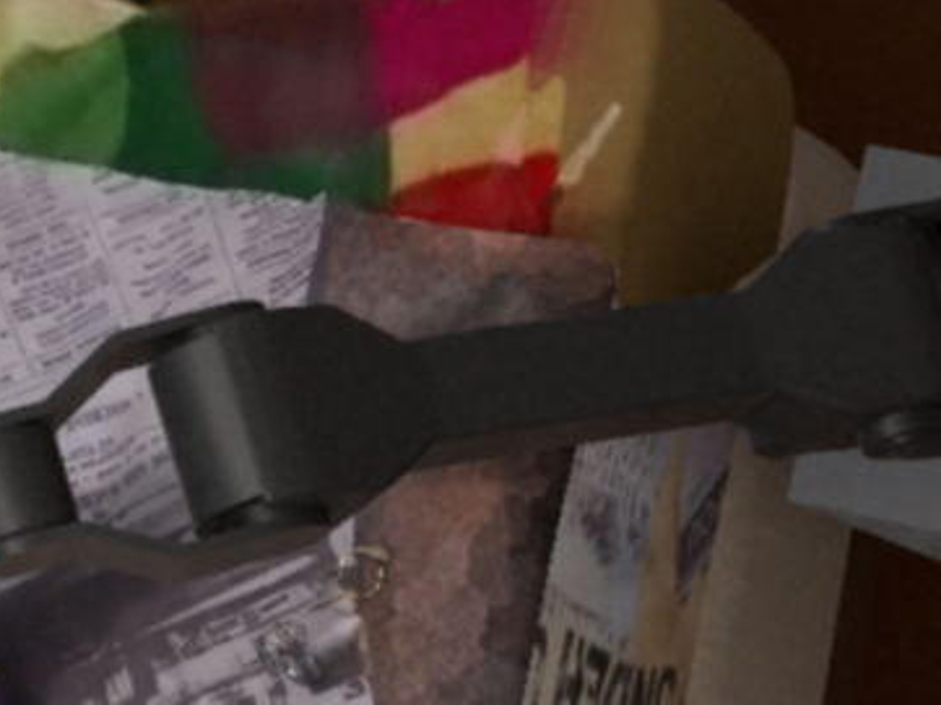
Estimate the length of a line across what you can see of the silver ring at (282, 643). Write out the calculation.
Real size ≈ 2.9 cm
Opposite edges: (274, 624), (307, 686)
Apparent size = √((307 - 274)² + (686 - 624)²) = 70 px
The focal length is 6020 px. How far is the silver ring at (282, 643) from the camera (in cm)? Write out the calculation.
Distance = focal length × real size / apparent size = 6020 × 2.9 / 70 = 249.4 cm
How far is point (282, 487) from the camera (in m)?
2.026
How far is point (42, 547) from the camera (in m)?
2.031
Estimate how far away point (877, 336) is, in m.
2.156
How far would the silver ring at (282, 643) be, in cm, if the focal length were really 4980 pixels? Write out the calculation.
Distance = focal length × real size / apparent size = 4980 × 2.9 / 70 = 206.3 cm
